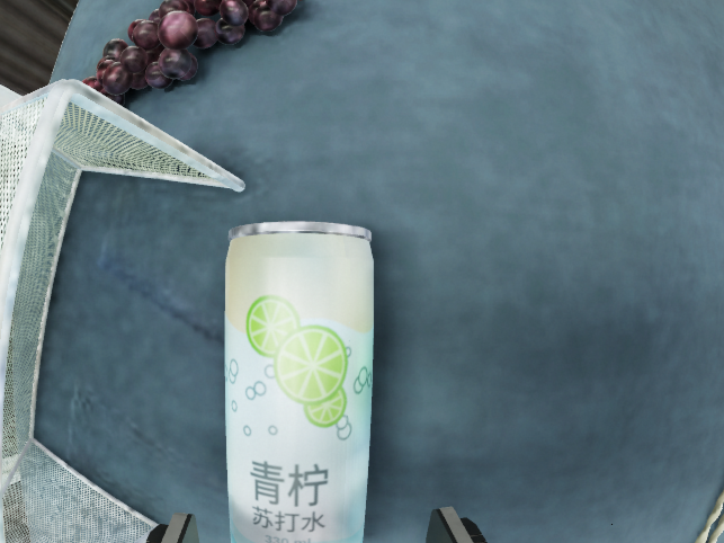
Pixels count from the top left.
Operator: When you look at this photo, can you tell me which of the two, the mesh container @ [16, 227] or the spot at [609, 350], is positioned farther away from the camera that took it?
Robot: the spot at [609, 350]
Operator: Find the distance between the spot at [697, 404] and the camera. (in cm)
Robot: 15.9 cm
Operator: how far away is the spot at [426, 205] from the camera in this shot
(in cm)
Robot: 17.5 cm
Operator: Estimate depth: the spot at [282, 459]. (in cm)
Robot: 11.8 cm
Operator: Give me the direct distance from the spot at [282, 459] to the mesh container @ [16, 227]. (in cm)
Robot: 10.3 cm
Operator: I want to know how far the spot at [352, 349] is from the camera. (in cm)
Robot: 12.9 cm
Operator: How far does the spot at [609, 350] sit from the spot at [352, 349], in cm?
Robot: 12.8 cm
